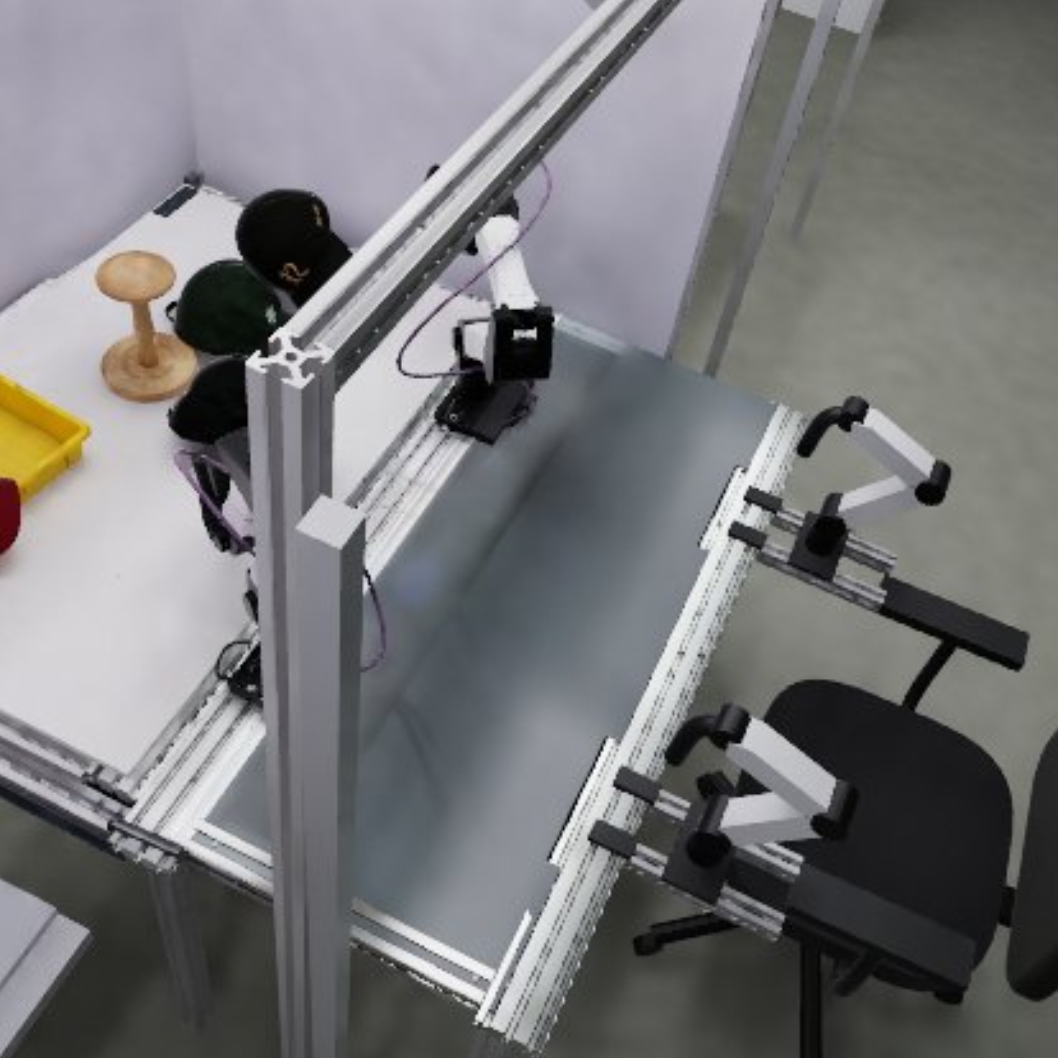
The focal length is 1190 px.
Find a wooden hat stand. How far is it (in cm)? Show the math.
Position in the image: (129, 361)
Edge pixels: (141, 250), (150, 403)
Apparent size = sqrt((150 - 141)^2 + (403 - 250)^2) = 153 px
True size ≈ 25.4 cm
Depth = focal length * true size / apparent size = 1190 * 25.4 / 153 = 197.6 cm
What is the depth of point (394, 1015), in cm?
213.6
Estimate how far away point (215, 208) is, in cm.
236.2
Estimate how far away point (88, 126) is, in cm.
207.8
